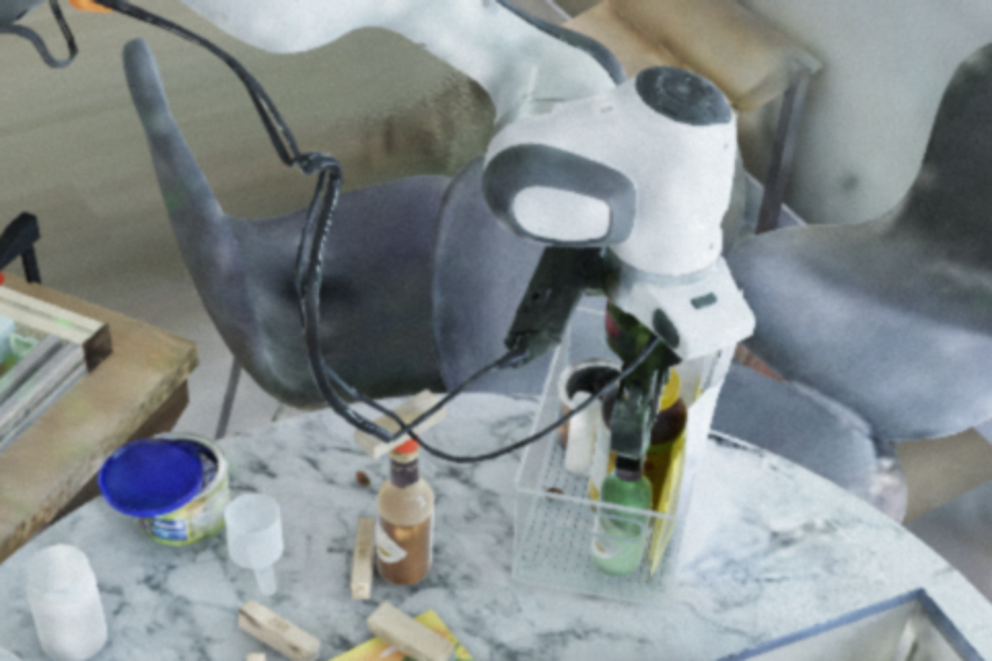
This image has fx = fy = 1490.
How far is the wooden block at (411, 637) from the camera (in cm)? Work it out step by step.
Actual size ≈ 7.9 cm
Endpoints: (372, 613), (448, 660)
Size in the image = sqrt((448 - 372)^2 + (660 - 613)^2) = 89 px
Depth = focal length * actual size / size in the image = 1490 * 7.9 / 89 = 132.3 cm
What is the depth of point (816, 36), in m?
2.682
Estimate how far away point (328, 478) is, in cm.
140.8
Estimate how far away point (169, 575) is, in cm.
130.3
